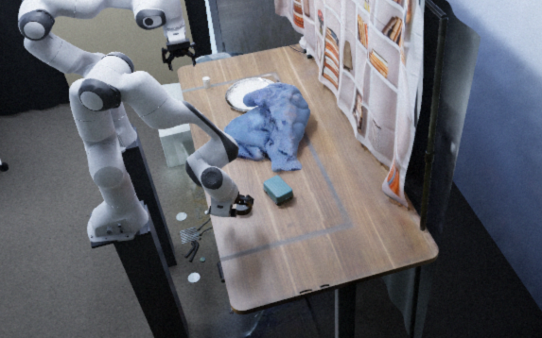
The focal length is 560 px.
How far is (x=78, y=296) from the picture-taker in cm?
298.4

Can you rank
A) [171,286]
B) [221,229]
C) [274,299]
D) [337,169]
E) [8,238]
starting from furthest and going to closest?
1. [8,238]
2. [171,286]
3. [337,169]
4. [221,229]
5. [274,299]

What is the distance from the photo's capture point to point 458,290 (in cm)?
281.3

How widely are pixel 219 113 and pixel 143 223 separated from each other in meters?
0.695

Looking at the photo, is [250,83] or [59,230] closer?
[250,83]

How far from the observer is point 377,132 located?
2137 mm

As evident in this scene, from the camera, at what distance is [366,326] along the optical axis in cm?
271.7

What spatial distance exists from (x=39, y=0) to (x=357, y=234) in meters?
1.409

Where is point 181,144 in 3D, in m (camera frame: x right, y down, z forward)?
(-0.558, -0.151, 3.532)

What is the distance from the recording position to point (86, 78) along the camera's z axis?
163.0cm

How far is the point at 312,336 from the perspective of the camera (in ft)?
8.871

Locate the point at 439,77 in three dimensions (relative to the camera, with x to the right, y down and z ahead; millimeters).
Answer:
(483, -262, 1599)

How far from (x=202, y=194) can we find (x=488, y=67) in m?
1.770

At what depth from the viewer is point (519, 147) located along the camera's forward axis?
8.391ft

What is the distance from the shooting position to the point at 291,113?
7.691ft

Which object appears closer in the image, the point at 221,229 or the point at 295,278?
the point at 295,278

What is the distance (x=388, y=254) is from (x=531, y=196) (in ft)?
3.317
